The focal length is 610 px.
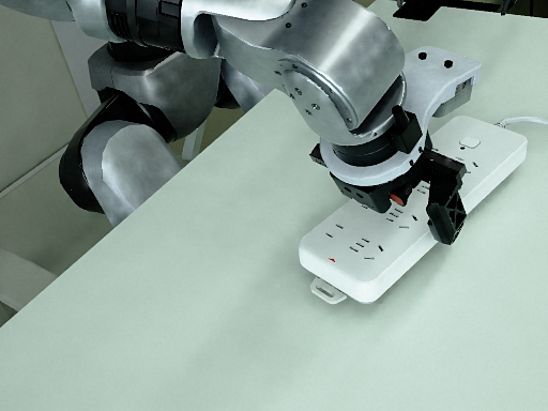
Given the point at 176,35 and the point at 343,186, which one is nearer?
the point at 176,35

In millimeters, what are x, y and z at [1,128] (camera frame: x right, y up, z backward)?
(-479, 135, -1070)

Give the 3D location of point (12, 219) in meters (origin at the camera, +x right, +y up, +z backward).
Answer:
(-0.436, -0.024, -1.013)

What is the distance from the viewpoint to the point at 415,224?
0.432 m

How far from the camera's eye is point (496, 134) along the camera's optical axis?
1.651ft

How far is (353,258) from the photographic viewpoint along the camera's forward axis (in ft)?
1.355

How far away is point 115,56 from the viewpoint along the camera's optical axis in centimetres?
65.9

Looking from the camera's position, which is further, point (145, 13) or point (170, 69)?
point (170, 69)

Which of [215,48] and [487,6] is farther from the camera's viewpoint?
[487,6]

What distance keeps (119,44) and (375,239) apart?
37.3cm

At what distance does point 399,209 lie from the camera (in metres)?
0.446

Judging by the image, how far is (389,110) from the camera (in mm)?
334

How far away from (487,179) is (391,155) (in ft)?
0.446

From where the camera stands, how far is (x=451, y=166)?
378 millimetres

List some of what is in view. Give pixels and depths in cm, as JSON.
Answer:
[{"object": "white cord", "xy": [539, 122], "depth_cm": 53.0}]

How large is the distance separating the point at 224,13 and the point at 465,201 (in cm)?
23.5

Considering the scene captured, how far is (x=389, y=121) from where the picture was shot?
332 millimetres

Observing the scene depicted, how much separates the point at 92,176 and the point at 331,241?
295mm
